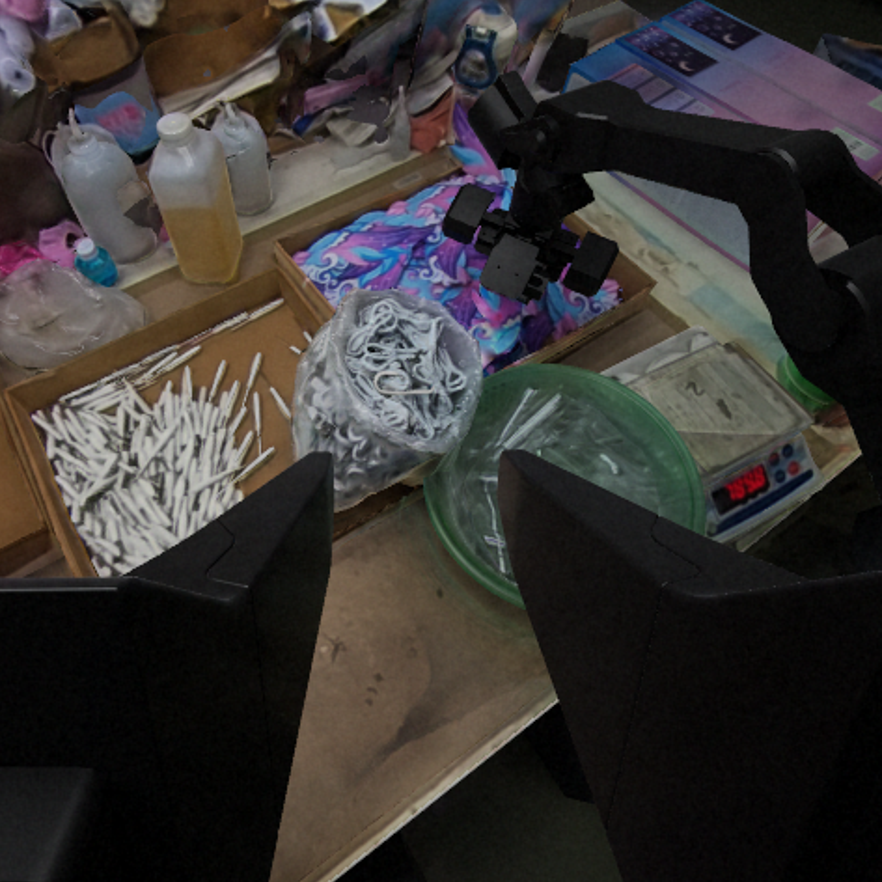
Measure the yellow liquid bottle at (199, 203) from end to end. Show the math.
True span ≈ 18.5 cm
Endpoints: (179, 147), (227, 279)
Apparent span = sqrt((227 - 179)^2 + (279 - 147)^2) = 140 px
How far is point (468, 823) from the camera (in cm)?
111.0
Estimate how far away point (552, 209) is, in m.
0.55
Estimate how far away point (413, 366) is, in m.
0.55
